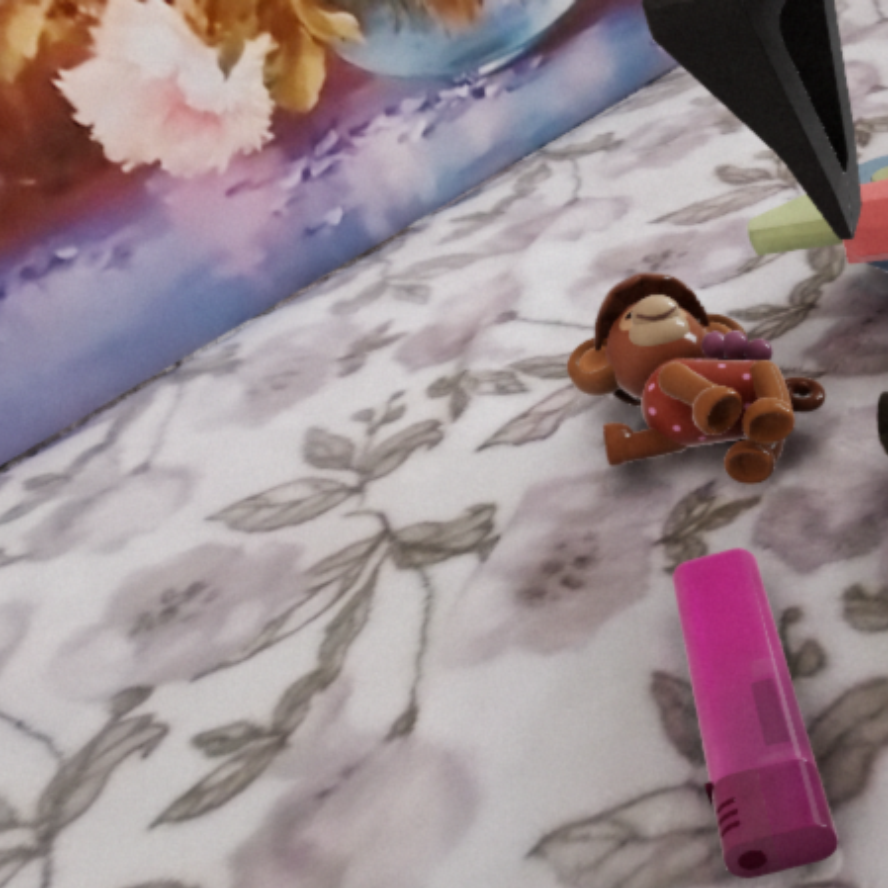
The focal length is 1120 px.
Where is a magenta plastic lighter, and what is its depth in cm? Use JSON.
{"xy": [722, 588], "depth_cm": 25.2}
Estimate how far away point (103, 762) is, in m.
0.283
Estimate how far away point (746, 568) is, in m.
0.256
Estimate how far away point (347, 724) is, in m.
0.267
